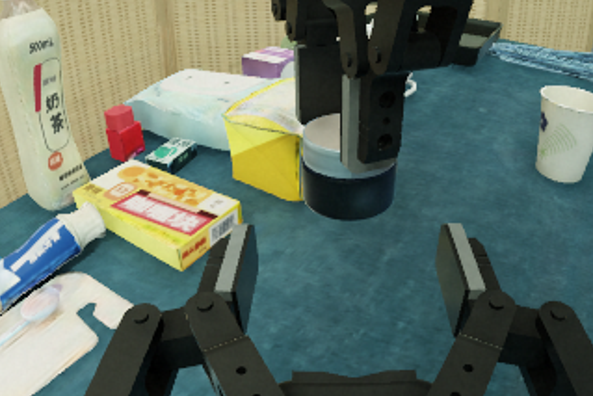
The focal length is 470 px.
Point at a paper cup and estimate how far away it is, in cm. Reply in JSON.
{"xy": [562, 134], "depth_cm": 42.6}
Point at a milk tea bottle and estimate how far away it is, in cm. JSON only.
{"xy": [38, 58], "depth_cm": 33.9}
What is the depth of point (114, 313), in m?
0.296
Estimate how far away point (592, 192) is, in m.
0.437
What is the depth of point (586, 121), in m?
0.408
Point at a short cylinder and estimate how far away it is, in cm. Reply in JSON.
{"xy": [372, 194], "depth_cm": 19.2}
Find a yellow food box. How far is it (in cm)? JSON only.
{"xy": [125, 190], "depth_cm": 39.5}
